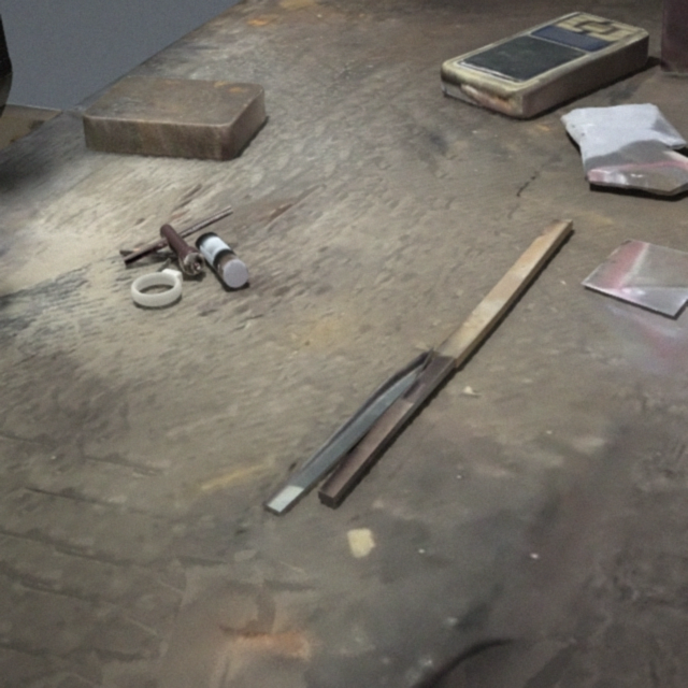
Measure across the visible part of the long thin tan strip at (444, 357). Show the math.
True size ~ 1.1 cm
Edge pixels: (435, 349), (456, 368)
Size in pixels = sqrt((456 - 435)**2 + (368 - 349)**2) = 28 px
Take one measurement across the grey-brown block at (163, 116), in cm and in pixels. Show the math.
True size ~ 9.6 cm
Edge pixels: (82, 112), (262, 122)
Size in pixels = sqrt((262 - 82)**2 + (122 - 112)**2) = 180 px
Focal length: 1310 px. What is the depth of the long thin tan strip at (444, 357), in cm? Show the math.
Depth = focal length * true size / size in pixels = 1310 * 1.1 / 28 = 51.5 cm
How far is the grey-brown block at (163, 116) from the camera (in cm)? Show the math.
Depth = focal length * true size / size in pixels = 1310 * 9.6 / 180 = 69.9 cm
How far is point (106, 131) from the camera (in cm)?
69.4
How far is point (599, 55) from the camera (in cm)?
73.2
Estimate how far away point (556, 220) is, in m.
0.595
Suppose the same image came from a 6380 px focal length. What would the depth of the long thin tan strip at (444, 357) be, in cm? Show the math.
Depth = focal length * true size / size in pixels = 6380 * 1.1 / 28 = 250.6 cm
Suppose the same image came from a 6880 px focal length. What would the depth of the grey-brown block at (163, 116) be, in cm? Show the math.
Depth = focal length * true size / size in pixels = 6880 * 9.6 / 180 = 366.9 cm
